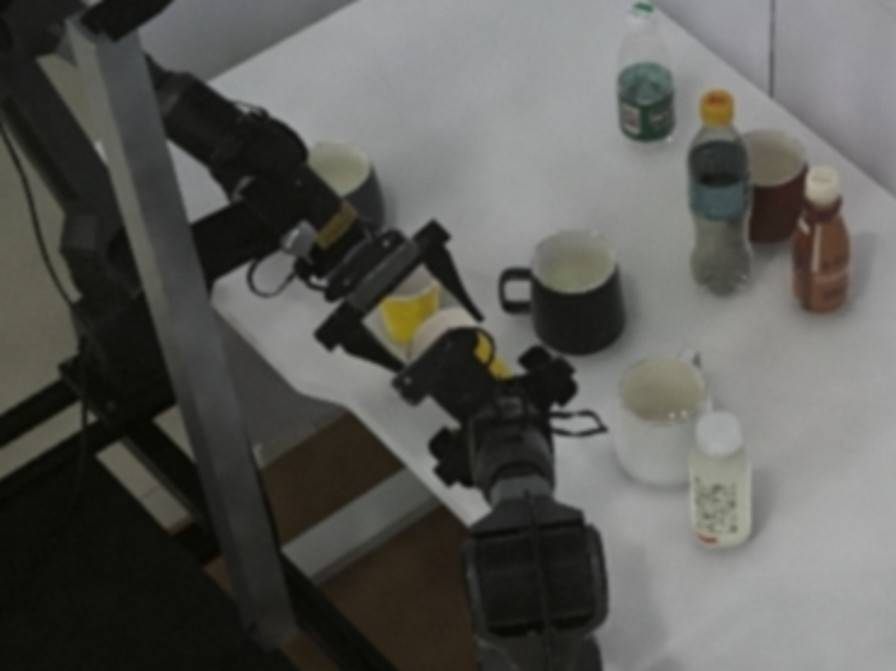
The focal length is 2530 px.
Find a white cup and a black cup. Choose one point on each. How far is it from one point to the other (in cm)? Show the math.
White cup: pixel (645, 391), depth ≈ 236.5 cm
Black cup: pixel (565, 318), depth ≈ 240.2 cm
Difference in the image plane ≈ 10.5 cm
Depth difference = 240.2 − 236.5 = 3.7 cm
Straight-line distance = √(difference in the image plane² + depth difference²) = √(10.5² + 3.7²) = 11.1 cm
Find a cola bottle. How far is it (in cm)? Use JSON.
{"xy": [720, 180], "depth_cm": 235.4}
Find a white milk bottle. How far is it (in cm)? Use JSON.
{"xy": [715, 475], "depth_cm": 222.0}
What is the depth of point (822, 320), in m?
2.477
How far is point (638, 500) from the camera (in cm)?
234.1
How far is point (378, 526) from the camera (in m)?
3.155
